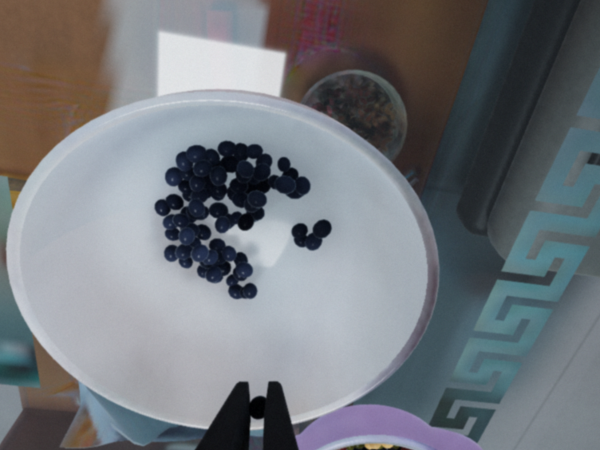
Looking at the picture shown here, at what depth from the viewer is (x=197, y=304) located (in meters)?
0.18

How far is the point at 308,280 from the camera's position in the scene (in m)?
0.18

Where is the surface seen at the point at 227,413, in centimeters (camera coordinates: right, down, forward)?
(-1.8, 4.6, 11.2)

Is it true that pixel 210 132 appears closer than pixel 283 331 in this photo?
Yes

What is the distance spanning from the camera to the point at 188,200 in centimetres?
16.6

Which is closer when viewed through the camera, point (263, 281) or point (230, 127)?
point (230, 127)

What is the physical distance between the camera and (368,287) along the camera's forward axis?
16.5cm

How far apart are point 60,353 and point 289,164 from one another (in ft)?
0.31

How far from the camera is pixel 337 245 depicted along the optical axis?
0.17 meters

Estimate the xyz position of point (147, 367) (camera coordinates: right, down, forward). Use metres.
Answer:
(-0.055, 0.051, 0.166)

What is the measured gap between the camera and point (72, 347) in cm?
14.7

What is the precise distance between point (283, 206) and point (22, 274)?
8.7 centimetres

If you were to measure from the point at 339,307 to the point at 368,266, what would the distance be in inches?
0.83

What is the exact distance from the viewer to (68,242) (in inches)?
5.72

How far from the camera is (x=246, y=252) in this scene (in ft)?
0.60

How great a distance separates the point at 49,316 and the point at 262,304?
0.251 feet

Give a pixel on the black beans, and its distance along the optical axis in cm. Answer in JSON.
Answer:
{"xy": [290, 183], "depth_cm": 15.4}

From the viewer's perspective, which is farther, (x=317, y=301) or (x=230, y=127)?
(x=317, y=301)
